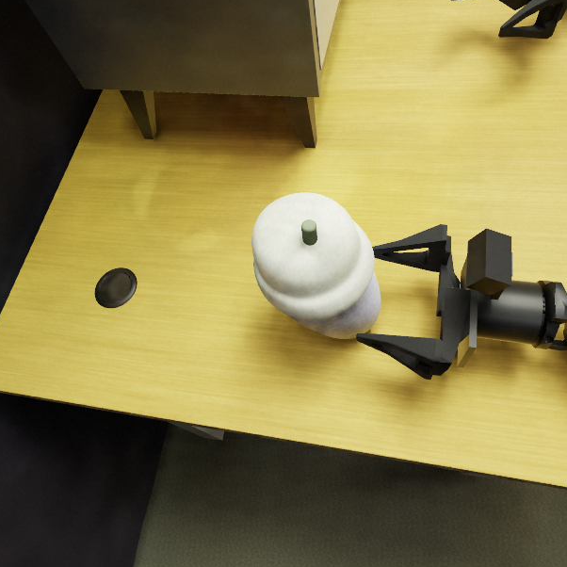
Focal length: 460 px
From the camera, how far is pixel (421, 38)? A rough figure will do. 71 centimetres
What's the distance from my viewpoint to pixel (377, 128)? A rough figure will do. 64 centimetres
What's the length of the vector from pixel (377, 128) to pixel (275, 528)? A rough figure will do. 94 centimetres
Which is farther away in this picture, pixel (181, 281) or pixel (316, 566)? Pixel (316, 566)
